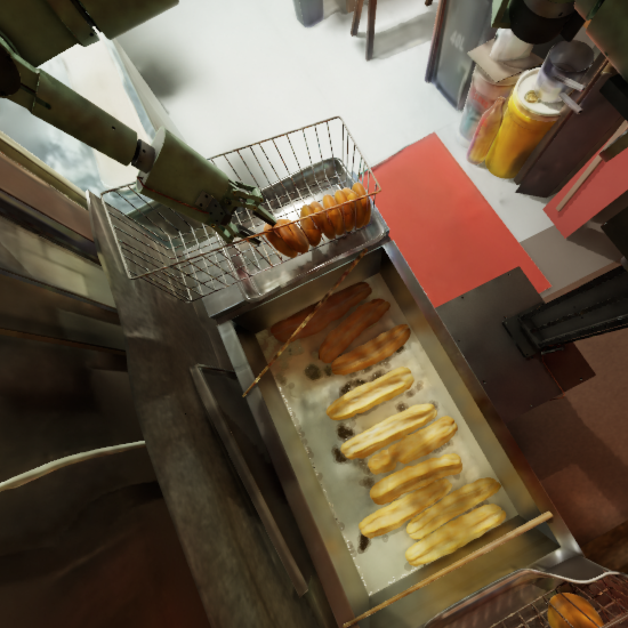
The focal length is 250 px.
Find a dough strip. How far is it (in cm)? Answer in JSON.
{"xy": [433, 548], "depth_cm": 64.0}
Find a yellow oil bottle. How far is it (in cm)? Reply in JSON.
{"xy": [474, 155], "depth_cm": 153.0}
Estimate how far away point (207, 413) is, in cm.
55.3
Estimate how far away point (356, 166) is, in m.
1.628
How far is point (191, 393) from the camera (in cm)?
53.2
